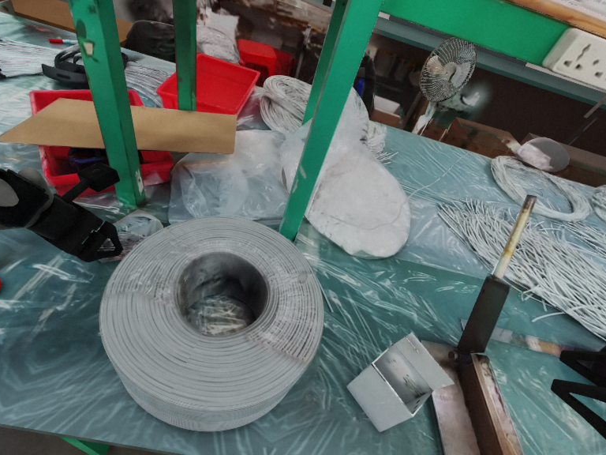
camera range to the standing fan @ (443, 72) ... 69 in.
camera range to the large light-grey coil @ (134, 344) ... 14 in.
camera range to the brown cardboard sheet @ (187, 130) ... 29 in.
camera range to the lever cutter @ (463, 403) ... 22 in.
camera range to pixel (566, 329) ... 30 in.
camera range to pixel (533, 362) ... 27 in.
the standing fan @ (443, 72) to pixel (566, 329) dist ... 59 in.
